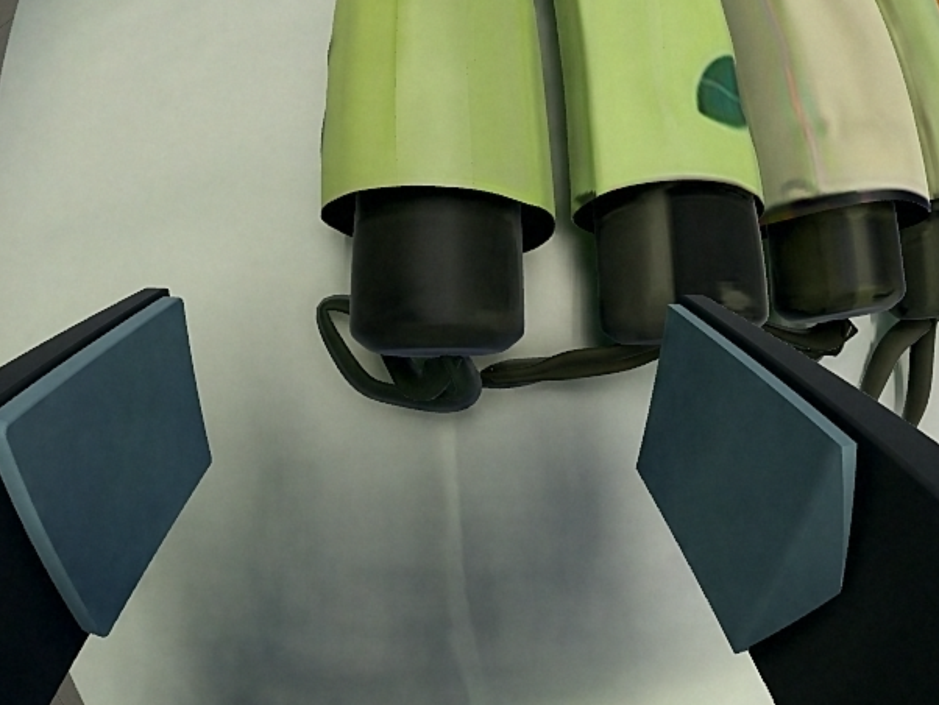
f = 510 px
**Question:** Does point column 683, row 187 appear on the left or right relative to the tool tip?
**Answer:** I'd say right.

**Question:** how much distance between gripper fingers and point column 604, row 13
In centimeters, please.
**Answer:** Point column 604, row 13 is 9.7cm away.

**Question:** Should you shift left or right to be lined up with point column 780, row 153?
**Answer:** Pretty sure it's right.

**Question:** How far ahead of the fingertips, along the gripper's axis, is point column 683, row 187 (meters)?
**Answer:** Still 0.039m.

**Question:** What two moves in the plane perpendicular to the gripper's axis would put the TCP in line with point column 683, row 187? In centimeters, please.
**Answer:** You'd move 5.6cm right and 2.8cm up.

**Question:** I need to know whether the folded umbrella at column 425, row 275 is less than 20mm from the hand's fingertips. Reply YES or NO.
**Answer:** NO

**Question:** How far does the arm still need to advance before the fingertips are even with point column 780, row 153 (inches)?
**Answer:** 2.0in in the pointing direction.

